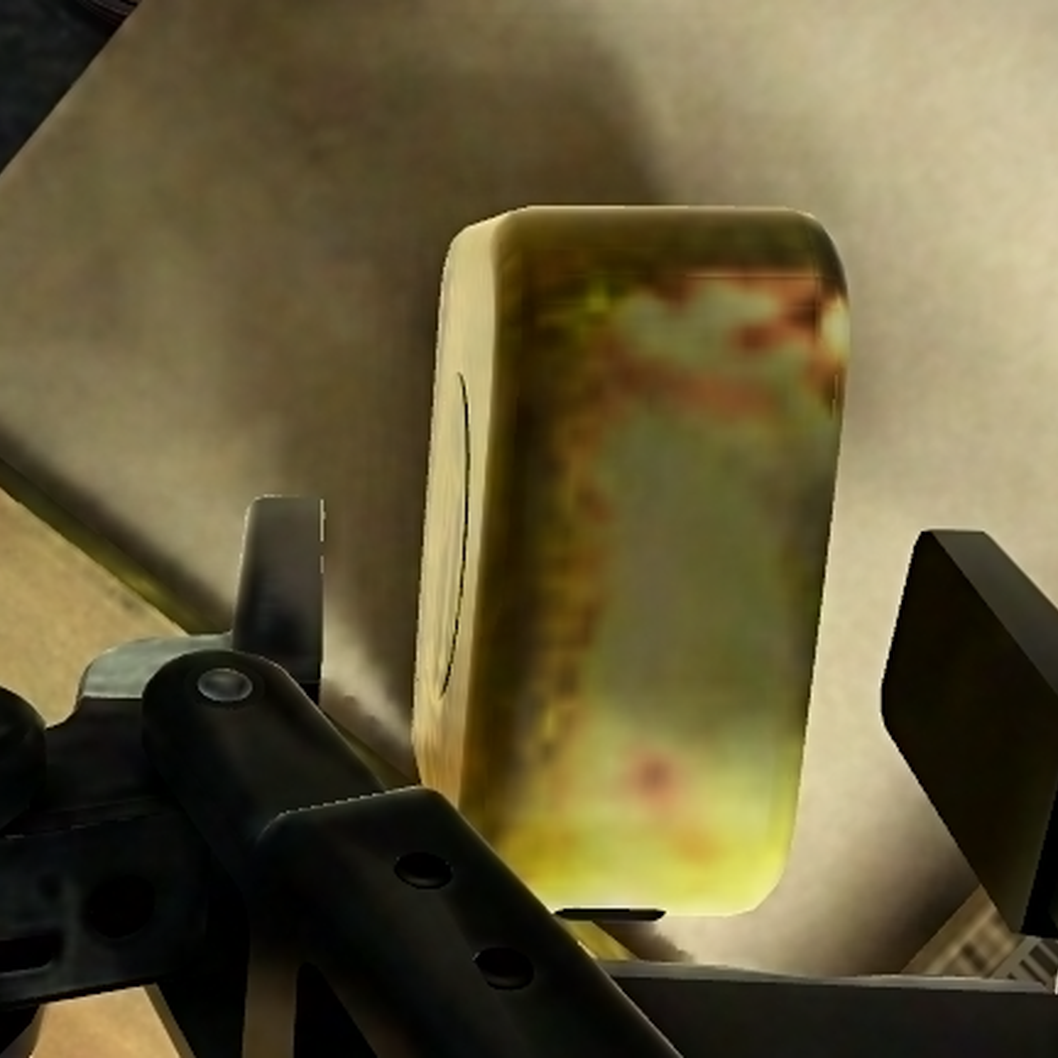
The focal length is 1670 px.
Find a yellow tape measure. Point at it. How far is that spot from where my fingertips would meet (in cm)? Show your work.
Where the fingertips would meet: at (600, 579), depth: about 17.1 cm
Yellow tape measure: at (623, 650), depth: about 15.5 cm
Ahead = object depth - fingertip depth = 15.5 - 17.1 = -1.6 cm
Right of the fingertips: about -0.1 cm
Down from the fingertips: about 0.6 cm
Straight-line distance = sqrt(ahead^2 + right^2 + down^2) = sqrt((-1.6)^2 + (-0.1)^2 + 0.6^2) = 1.7 cm
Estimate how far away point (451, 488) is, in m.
0.18
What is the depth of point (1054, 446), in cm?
22.2
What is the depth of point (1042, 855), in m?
0.13
